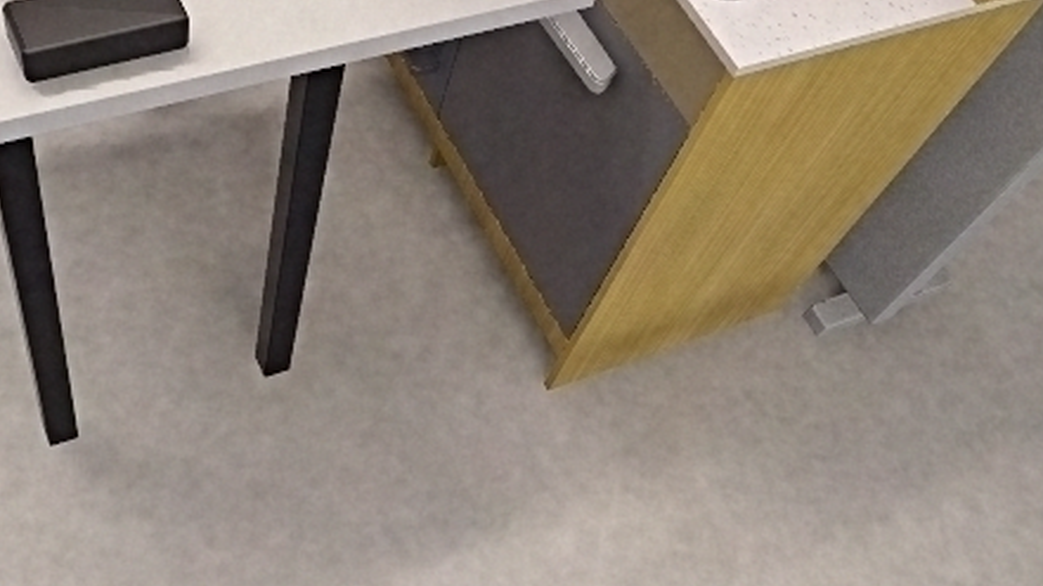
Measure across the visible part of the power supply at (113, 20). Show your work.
True size ≈ 13.3 cm
Opposite edges: (9, 44), (184, 5)
Size in the image = √((184 − 9)² + (44 − 5)²) = 179 px
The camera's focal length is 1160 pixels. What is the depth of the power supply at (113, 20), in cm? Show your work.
Depth = focal length × true size / size in the image = 1160 × 13.3 / 179 = 86.2 cm
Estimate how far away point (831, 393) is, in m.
1.57
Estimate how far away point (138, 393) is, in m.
1.42
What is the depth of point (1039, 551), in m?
1.49
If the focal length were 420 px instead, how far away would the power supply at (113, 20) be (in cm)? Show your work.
Depth = focal length × true size / size in the image = 420 × 13.3 / 179 = 31.2 cm
